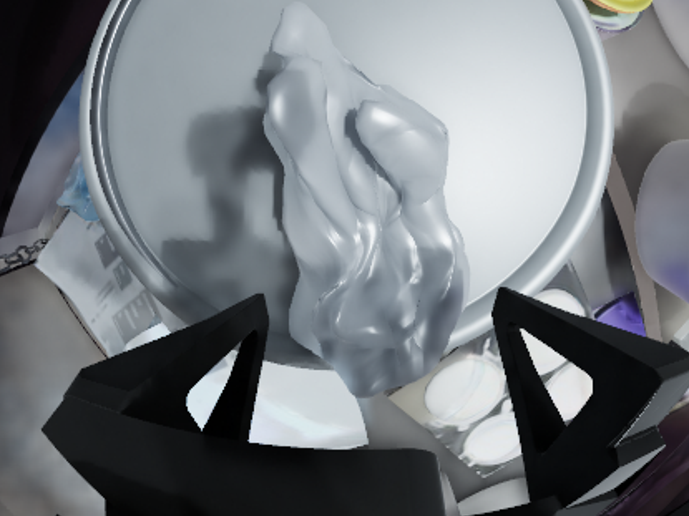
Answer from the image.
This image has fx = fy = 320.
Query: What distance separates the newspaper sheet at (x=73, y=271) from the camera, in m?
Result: about 0.384 m
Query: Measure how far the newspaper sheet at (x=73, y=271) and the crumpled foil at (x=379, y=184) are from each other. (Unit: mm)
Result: about 525 mm
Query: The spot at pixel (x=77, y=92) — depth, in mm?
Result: about 255 mm
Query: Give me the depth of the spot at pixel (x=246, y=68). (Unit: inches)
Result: about 6.3 in
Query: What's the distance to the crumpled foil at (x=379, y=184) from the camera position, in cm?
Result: about 13.0 cm
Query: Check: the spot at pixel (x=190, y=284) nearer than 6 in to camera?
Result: no
